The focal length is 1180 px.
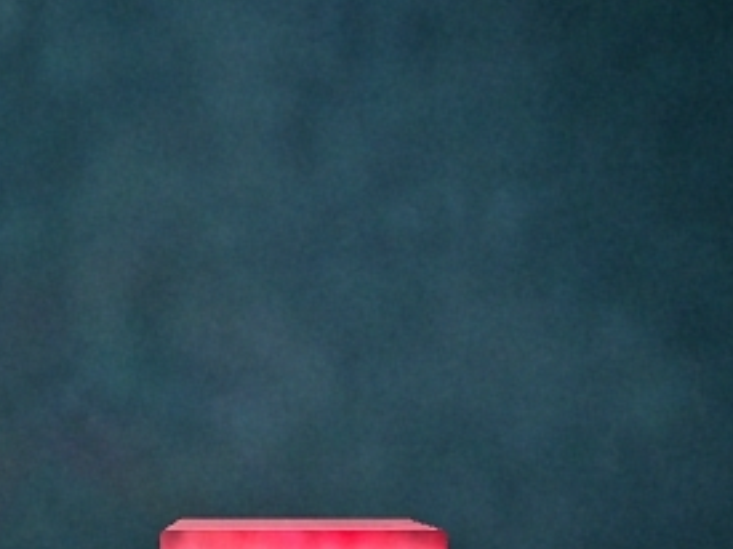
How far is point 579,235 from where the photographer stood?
0.605 ft

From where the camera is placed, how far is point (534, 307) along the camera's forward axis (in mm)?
182

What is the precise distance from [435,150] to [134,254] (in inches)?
1.94

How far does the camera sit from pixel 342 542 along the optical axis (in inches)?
5.52

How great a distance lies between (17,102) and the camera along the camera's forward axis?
0.180m

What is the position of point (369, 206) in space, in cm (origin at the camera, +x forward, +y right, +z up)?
(18.2, 0.0, 1.0)

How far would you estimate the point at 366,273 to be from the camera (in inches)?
7.10

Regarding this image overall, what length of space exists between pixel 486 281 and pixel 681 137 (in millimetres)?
38

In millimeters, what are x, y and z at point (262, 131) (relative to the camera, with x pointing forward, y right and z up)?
(183, -16, 22)

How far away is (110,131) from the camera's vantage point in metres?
0.180

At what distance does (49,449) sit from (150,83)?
0.058 meters

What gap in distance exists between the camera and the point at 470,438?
17.8 cm

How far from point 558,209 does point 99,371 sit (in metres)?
0.074

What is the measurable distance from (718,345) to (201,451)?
0.080 metres

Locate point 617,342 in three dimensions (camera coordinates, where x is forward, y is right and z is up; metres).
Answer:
(0.182, 0.038, -0.010)

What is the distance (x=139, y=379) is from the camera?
175mm

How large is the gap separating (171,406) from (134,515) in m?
0.017

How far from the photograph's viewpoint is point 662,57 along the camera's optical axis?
7.49 inches
